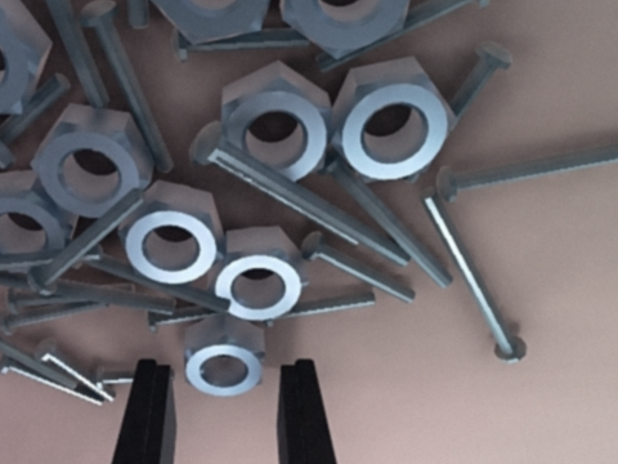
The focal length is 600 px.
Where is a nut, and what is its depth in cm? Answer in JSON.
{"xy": [197, 338], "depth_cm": 13.2}
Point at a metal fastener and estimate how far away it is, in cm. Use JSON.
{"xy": [406, 239], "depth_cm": 11.8}
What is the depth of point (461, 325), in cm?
13.9
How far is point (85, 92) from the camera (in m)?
0.10
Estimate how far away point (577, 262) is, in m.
0.13
